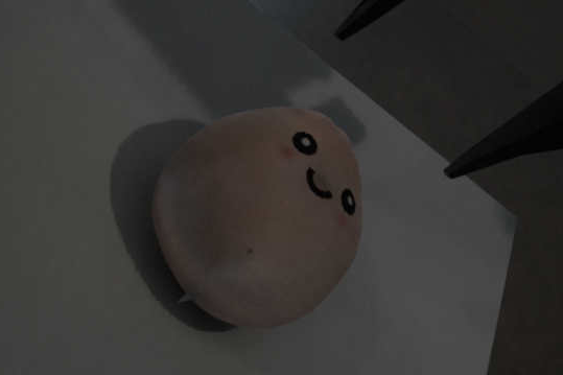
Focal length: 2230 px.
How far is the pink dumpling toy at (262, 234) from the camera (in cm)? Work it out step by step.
Real size ≈ 9.0 cm
Edges: (242, 111), (277, 325)
Size in pixels = √((277 − 242)² + (325 − 111)²) = 217 px
Depth = focal length × real size / size in pixels = 2230 × 9.0 / 217 = 92.5 cm
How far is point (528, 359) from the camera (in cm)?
227.5
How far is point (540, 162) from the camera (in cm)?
242.1
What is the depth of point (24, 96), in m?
0.925
